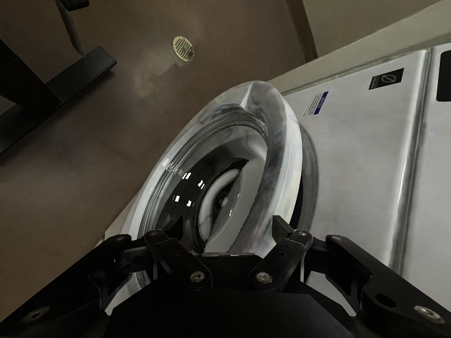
For a straight-on approach to the spot at pixel 241,121, shift the end effector 3.5 cm right and 16.0 cm up.
Ignoring sideways offset, the spot at pixel 449,76 is ahead of the fingertips along the gripper's axis by 3.3 cm.
In the pointing direction, the distance still to close between the jaws and the spot at pixel 241,121 is 21.0 cm.
The distance between the lens and the spot at pixel 167,175 is 50.0 cm.
